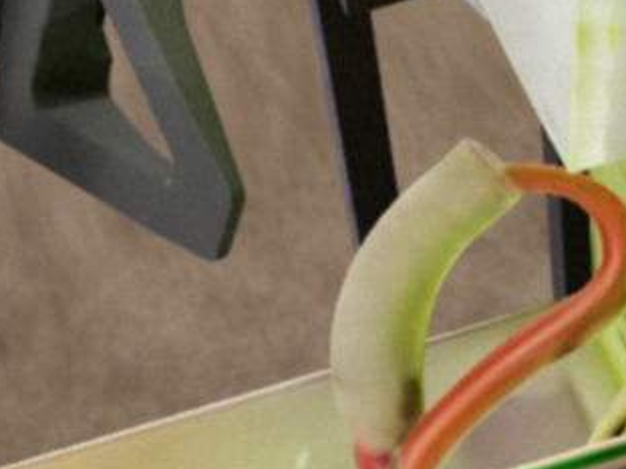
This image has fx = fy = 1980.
- Euclidean the spot at pixel (196, 212)–the spot at pixel (49, 5) (centimeters): 5
- measured depth of the spot at pixel (49, 5) (centimeters): 34
- the spot at pixel (11, 123) distance from viewpoint (centimeters): 36
- viewer distance to the spot at pixel (149, 55) (centimeters): 32
- depth gap the spot at pixel (413, 315) vs the spot at pixel (7, 61) (centimeters): 16
- the spot at pixel (488, 212) or the spot at pixel (196, 212) in front: spot at pixel (196, 212)
